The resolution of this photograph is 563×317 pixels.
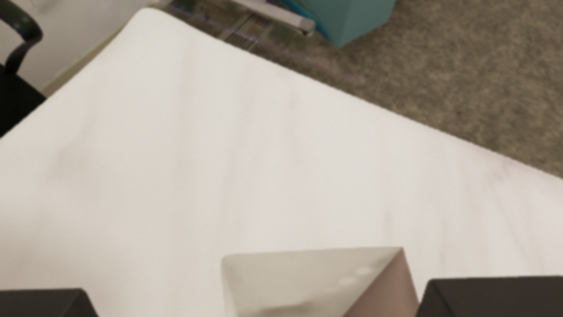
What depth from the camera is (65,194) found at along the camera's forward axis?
0.380 metres

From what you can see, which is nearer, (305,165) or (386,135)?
(305,165)

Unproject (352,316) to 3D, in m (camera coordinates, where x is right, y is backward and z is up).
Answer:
(0.047, -0.255, -0.104)

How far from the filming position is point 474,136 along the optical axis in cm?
148.2

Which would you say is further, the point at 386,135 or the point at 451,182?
the point at 386,135

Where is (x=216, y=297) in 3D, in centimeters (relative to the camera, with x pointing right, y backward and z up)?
(-5.7, -34.0, -12.2)

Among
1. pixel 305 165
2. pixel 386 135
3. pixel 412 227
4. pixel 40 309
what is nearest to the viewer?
pixel 40 309

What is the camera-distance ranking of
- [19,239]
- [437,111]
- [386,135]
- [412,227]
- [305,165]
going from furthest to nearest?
[437,111]
[386,135]
[305,165]
[412,227]
[19,239]

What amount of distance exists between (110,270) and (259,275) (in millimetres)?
198

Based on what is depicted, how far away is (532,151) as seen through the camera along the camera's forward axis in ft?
4.833

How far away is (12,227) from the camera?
1.166ft

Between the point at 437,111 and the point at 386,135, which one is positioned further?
the point at 437,111

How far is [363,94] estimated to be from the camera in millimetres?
1543

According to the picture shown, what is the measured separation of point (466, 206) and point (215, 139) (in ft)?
0.919

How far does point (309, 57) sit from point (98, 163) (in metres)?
1.325

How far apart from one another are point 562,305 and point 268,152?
39.6 cm

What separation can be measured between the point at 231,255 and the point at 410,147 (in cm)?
33.1

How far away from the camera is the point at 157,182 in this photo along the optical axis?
1.309ft

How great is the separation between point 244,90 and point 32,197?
0.827 feet

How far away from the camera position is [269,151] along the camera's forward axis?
17.23 inches

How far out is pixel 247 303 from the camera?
0.234 m

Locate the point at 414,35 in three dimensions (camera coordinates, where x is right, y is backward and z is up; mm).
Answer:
(586, -1792, 540)

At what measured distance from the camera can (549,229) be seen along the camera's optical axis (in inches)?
16.56
